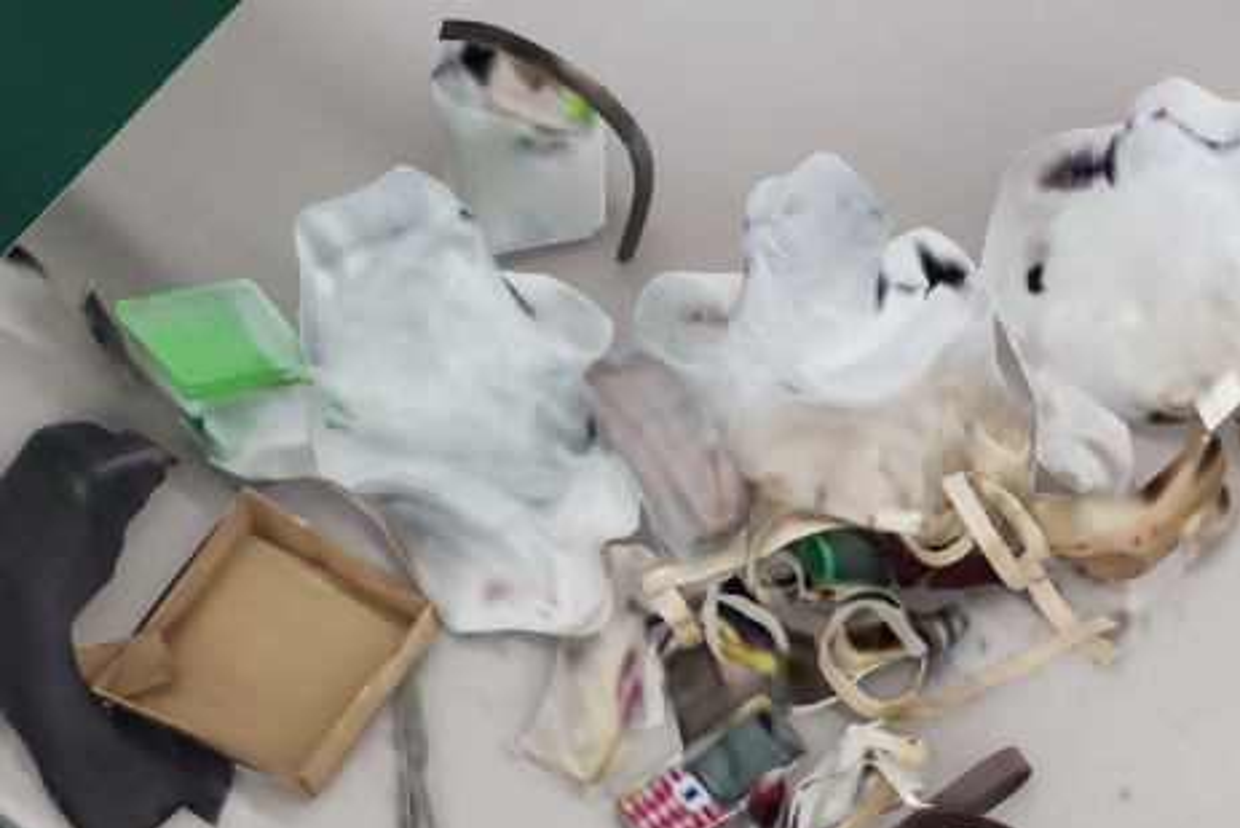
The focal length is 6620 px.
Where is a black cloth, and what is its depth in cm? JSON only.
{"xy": [68, 507], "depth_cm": 443.5}
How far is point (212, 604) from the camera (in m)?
4.470
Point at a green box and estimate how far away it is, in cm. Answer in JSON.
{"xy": [204, 338], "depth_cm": 441.0}
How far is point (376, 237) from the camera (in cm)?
431.7
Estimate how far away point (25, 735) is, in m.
4.415
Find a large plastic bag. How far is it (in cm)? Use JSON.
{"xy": [432, 373], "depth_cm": 435.9}
